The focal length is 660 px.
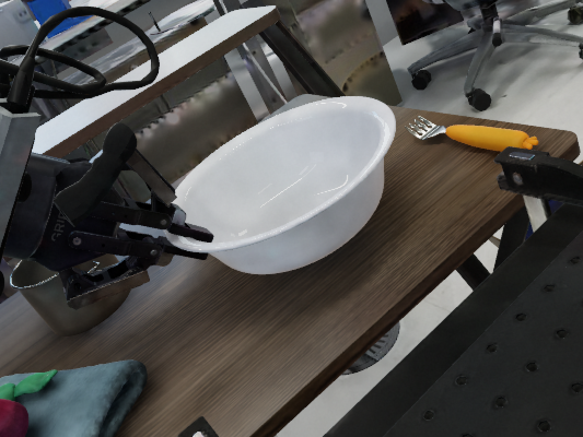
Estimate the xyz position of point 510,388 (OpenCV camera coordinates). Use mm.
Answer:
(107, 83, 319)

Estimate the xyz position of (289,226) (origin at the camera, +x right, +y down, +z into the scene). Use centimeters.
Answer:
(-0.1, 0.6, 44.9)

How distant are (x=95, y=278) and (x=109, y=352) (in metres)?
0.106

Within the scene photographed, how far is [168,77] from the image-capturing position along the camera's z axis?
0.757 meters

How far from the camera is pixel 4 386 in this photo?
0.530 m

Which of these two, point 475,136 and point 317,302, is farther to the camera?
point 475,136

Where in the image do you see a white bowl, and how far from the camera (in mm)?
(292,190), 622 mm

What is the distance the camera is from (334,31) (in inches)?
86.36

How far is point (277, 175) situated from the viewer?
627 millimetres

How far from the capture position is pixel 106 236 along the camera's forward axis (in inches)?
18.99

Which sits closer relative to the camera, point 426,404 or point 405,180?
point 426,404

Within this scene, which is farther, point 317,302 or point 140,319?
point 140,319

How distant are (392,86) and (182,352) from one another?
1.956 metres

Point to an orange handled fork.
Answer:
(473, 139)

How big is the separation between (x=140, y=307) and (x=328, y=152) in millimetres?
230

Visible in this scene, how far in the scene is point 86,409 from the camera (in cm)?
47.7

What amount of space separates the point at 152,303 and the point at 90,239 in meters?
0.162

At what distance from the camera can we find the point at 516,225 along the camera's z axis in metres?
0.693

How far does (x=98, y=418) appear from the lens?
1.547 ft
